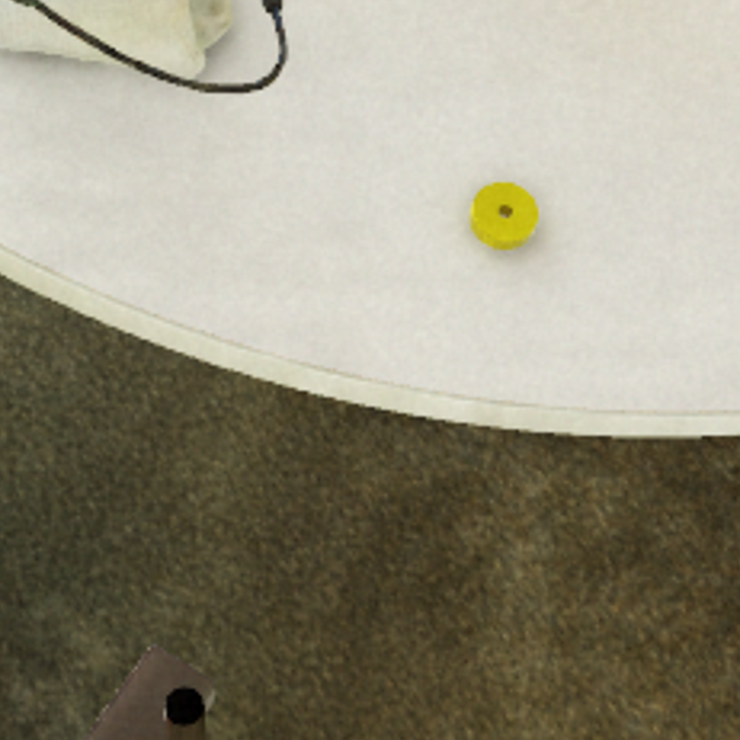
What is the depth value of the small yellow disc seen at x=494, y=232? I need it in metres. 1.01 metres
What is the depth value of the spot at x=177, y=485? I need it in metres. 1.71 metres
What is the depth value of the spot at x=584, y=571? I need it in metres. 1.72 metres
What is the depth value of the spot at x=421, y=232? I need it in metres. 1.02 metres
What is the depth value of the spot at x=616, y=475? I need it in metres. 1.76 metres
